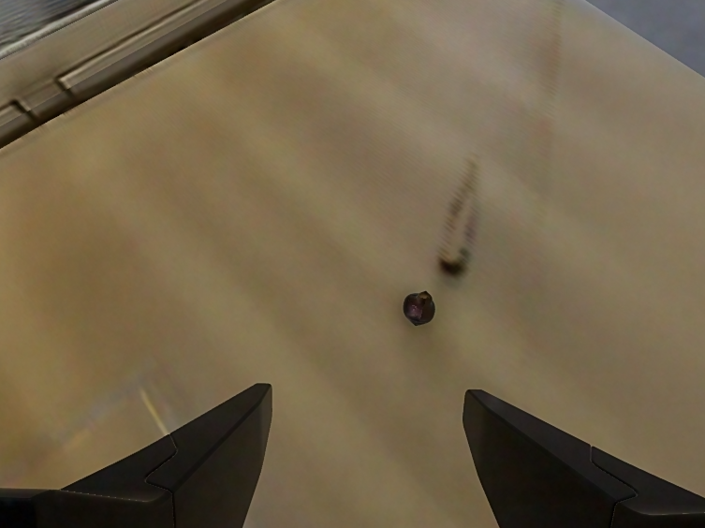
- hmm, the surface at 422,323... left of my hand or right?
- Right, no doubt.
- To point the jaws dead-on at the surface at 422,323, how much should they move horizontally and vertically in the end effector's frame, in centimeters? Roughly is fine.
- Go 4 centimeters right and 2 centimeters down.
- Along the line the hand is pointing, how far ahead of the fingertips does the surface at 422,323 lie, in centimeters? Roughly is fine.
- Still 13 centimeters.
